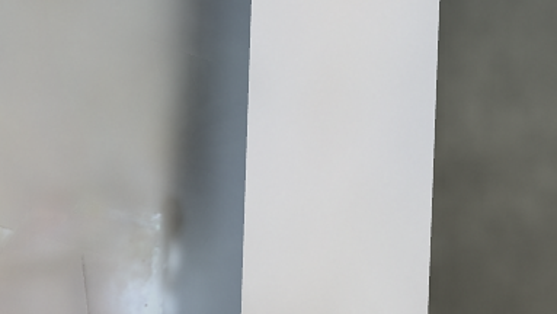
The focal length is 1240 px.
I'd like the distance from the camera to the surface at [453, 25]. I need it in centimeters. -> Approximately 334 cm.
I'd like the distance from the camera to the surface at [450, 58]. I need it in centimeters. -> Approximately 334 cm.
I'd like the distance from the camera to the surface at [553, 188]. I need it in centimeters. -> Approximately 313 cm.
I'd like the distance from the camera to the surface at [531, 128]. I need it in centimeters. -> Approximately 317 cm.
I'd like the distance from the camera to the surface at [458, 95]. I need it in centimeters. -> Approximately 332 cm.
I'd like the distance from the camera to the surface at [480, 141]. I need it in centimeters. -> Approximately 328 cm.
